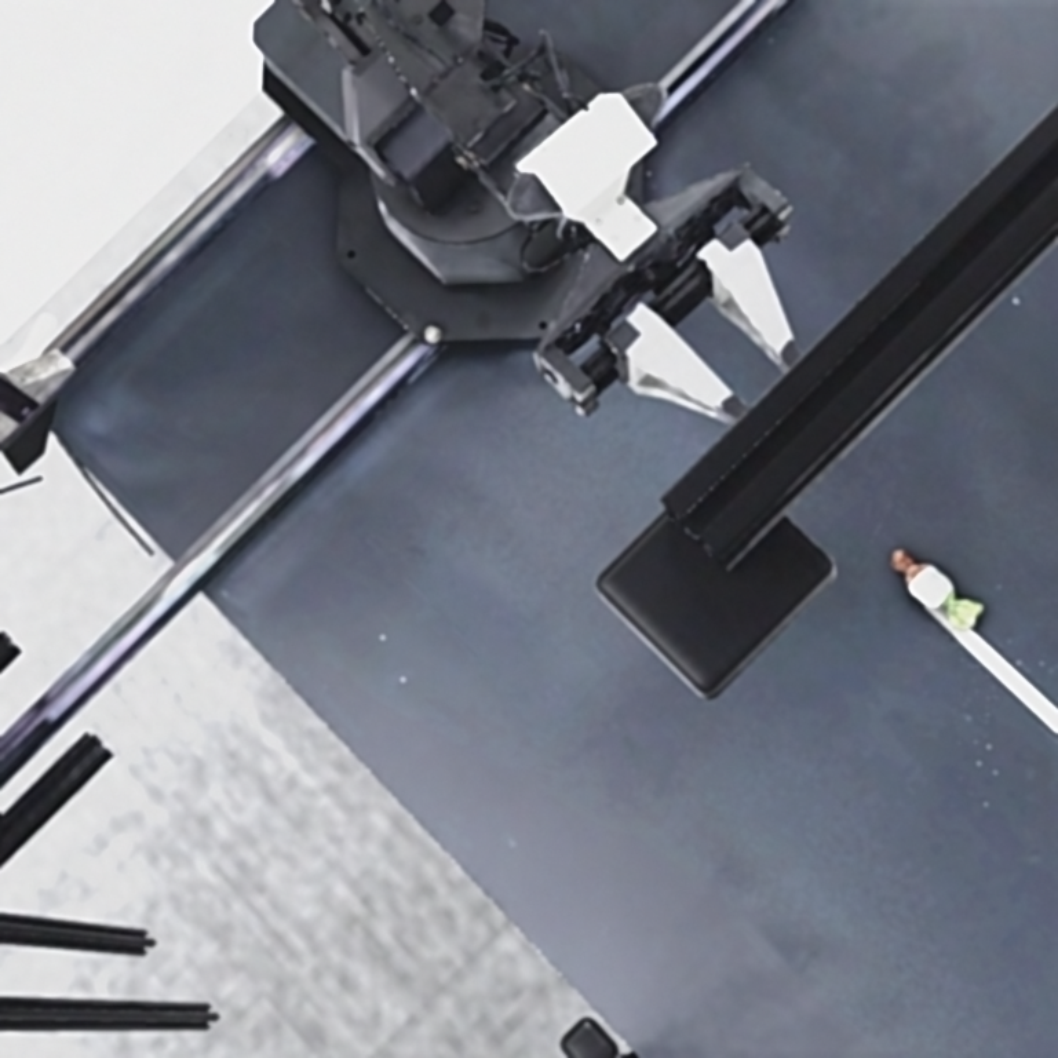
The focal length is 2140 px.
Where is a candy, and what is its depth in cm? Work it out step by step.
Position in the image: (925, 590)
Endpoints: (892, 559), (973, 622)
Apparent size = √((973 − 892)² + (622 − 559)²) = 103 px
Physical size ≈ 6.4 cm
Depth = focal length × physical size / apparent size = 2140 × 6.4 / 103 = 133.0 cm
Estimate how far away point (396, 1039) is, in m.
2.074
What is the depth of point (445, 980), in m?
2.077
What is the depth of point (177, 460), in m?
1.447
